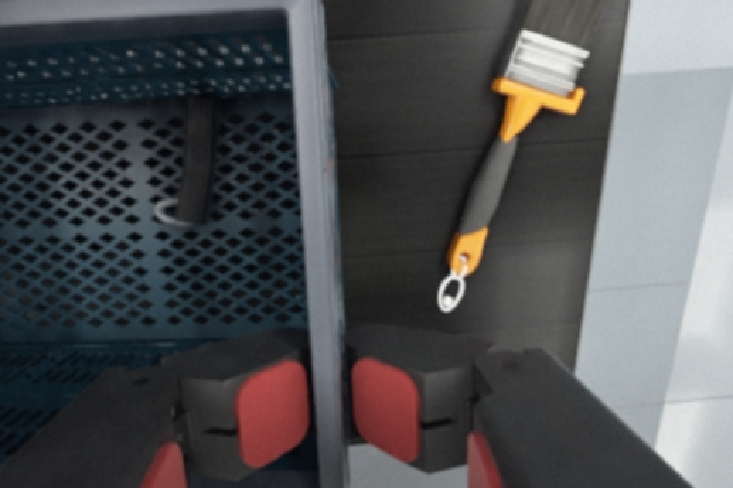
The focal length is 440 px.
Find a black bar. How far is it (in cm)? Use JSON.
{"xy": [200, 149], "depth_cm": 27.9}
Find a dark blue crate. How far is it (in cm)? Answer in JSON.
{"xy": [10, 398], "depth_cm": 25.9}
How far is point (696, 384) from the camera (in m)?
1.307
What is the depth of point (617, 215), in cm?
109.4
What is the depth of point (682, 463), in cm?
142.3
